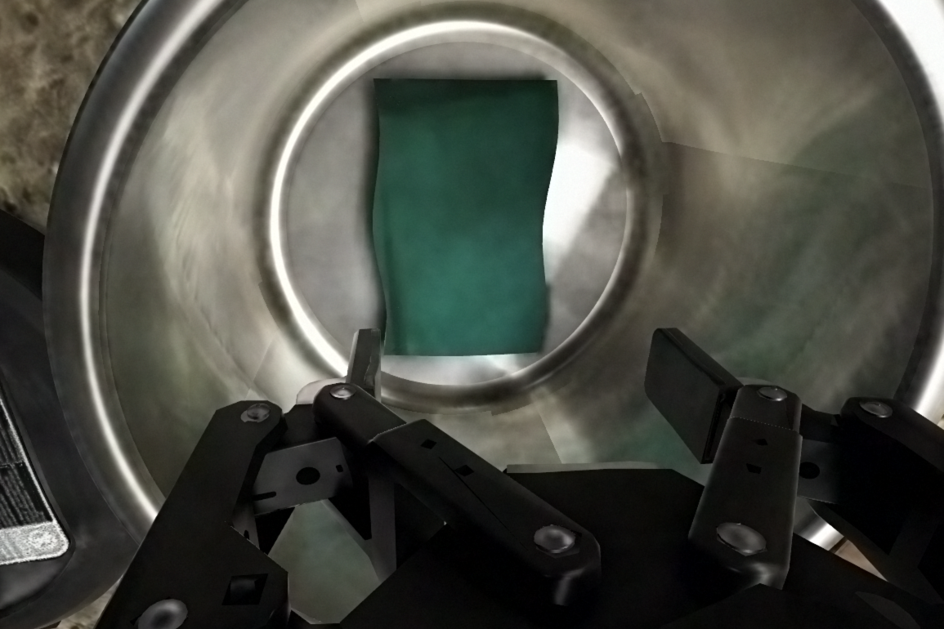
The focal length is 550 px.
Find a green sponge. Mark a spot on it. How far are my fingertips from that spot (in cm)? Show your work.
Where the fingertips would meet: at (509, 345), depth ≈ 17.3 cm
Green sponge: at (455, 274), depth ≈ 23.7 cm
Ahead = object depth - fingertip depth = 23.7 - 17.3 = 6.4 cm
Right of the fingertips ≈ -1.3 cm
Down from the fingertips ≈ -2.9 cm
Straight-line distance = sqrt(ahead^2 + right^2 + down^2) = sqrt(6.4^2 + (-1.3)^2 + (-2.9)^2) = 7.1 cm
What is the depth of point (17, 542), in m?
0.234
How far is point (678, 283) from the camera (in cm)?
22.7
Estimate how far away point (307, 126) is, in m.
0.220
